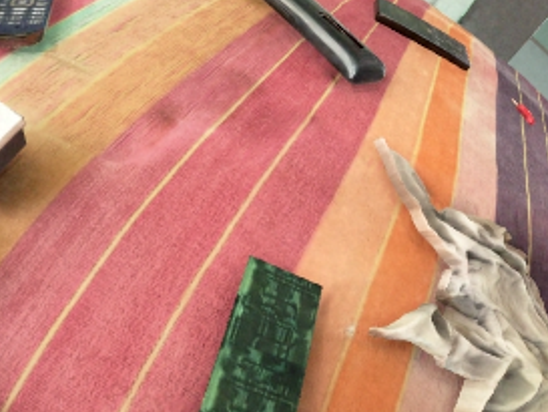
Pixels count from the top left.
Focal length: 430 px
In terms of distance from the camera, does pixel (235, 372) exceed the crumpled rag @ (494, 330)? -> No
When you look at this photo, can you tell me which of the two, pixel (454, 214) or pixel (538, 402), is positioned farther away from the camera that took it? Use a full sentence. -> Depth comparison of pixel (454, 214) and pixel (538, 402): the farther is pixel (454, 214).
how far away is pixel (490, 372) from the camera in this shot
Measure in mm. Use a full sentence. -> From where the picture was taken, pixel (490, 372) is about 197 millimetres away.
Please tell me the depth of pixel (5, 45) as seen from the camera. Measure in mm. Use a full sentence. -> The distance from the camera to pixel (5, 45) is 232 millimetres.
Which of pixel (265, 292) or pixel (456, 238) is the shorter distance from the camera? Use a full sentence. -> In the comparison between pixel (265, 292) and pixel (456, 238), the closer to the camera is pixel (265, 292).
Next, the distance between pixel (490, 372) and the crumpled rag @ (494, 330). Measure in mm. Use a full sentence. -> Going straight from pixel (490, 372) to the crumpled rag @ (494, 330) covers 29 millimetres.
Give me the direct distance from pixel (454, 214) to pixel (538, 402). Measure in mm. Use a full sentence. -> Measured in 3D, the distance from pixel (454, 214) to pixel (538, 402) is 134 millimetres.
